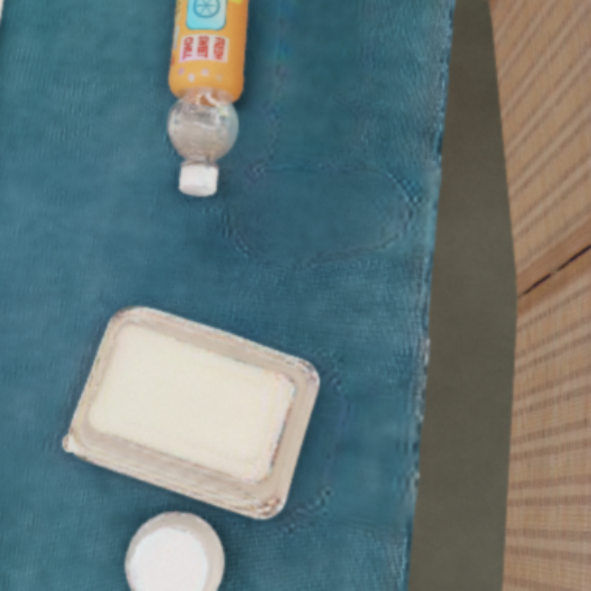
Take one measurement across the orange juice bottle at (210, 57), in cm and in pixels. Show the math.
True span: about 6.0 cm
Edge pixels: (171, 55), (244, 60)
Apparent span = sqrt((244 - 171)^2 + (60 - 55)^2) = 73 px
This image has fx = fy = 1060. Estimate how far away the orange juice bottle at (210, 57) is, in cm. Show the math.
Distance = focal length * true span / apparent span = 1060 * 6.0 / 73 = 87.1 cm
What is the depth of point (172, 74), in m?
0.863
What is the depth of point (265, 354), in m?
0.838
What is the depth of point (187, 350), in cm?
78.9
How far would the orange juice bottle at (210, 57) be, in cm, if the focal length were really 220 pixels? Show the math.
Distance = focal length * true span / apparent span = 220 * 6.0 / 73 = 18.1 cm
